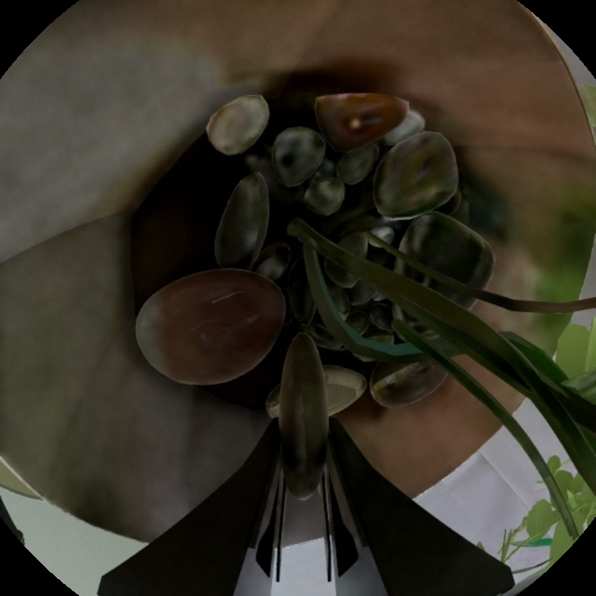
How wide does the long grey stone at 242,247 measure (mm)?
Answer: 15 millimetres
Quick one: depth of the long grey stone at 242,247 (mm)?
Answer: 77 millimetres
